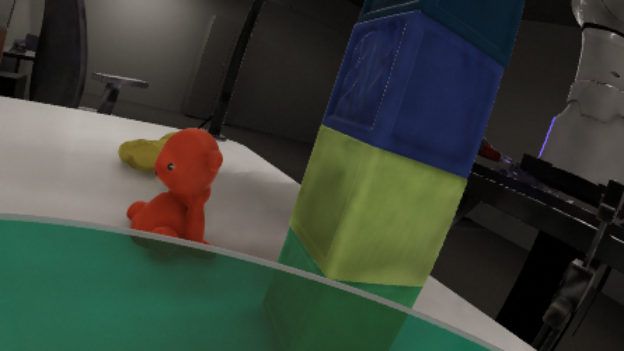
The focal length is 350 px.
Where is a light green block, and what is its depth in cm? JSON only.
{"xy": [361, 201], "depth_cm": 12.7}
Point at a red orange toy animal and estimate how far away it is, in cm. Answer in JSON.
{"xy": [185, 216], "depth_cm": 21.7}
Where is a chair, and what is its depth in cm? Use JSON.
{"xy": [52, 84], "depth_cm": 106.8}
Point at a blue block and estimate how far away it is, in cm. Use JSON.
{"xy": [431, 72], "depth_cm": 12.1}
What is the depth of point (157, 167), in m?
0.20
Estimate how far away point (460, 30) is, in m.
0.12
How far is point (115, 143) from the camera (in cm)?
41.1
